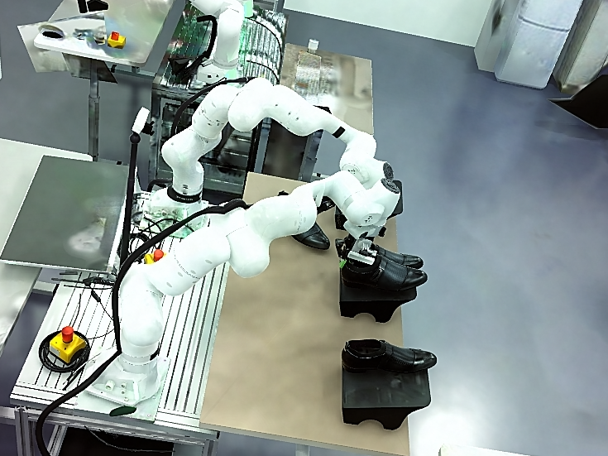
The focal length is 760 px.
1. How far from the camera would you say the black shoe @ <389, 277> is? In feet, please. Round it.
Approximately 8 feet
2. Say which is more distant from the camera: the spot at <252, 228> or the cable coil @ <83, 359>.
The cable coil @ <83, 359>
3. If you measured straight from the black stand @ <373, 400> to the spot at <69, 441> with a ruler, what would you get? In feet, please. Round it.
Approximately 4 feet
